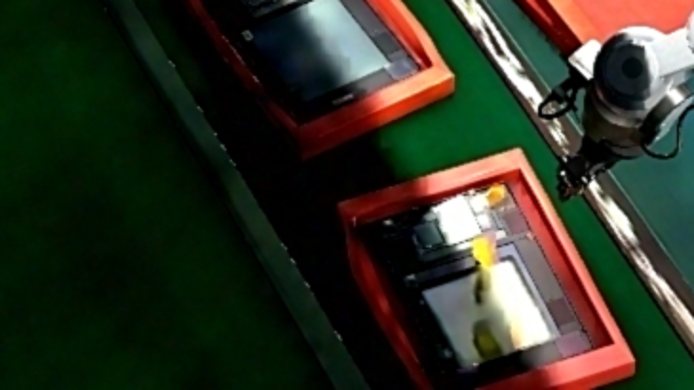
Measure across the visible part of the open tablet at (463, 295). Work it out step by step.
Physical size ≈ 17.1 cm
Edge pixels: (416, 318), (547, 255)
Size in the image = sqrt((547 - 416)^2 + (318 - 255)^2) = 145 px
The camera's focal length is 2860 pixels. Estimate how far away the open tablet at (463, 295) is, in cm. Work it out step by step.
Distance = focal length * physical size / size in the image = 2860 * 17.1 / 145 = 337.3 cm
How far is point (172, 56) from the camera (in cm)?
349.2
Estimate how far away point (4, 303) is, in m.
3.22
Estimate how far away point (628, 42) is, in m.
2.93
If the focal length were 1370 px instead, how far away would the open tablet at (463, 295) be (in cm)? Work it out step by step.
Distance = focal length * physical size / size in the image = 1370 * 17.1 / 145 = 161.6 cm
